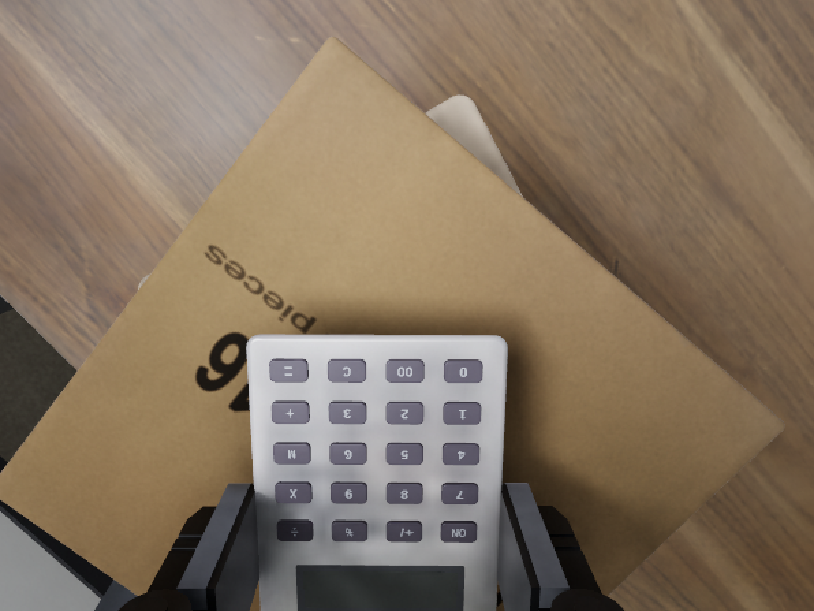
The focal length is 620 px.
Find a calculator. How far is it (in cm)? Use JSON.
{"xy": [359, 431], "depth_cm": 13.3}
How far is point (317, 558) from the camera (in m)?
0.140
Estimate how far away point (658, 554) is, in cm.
39.8
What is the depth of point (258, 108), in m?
0.336
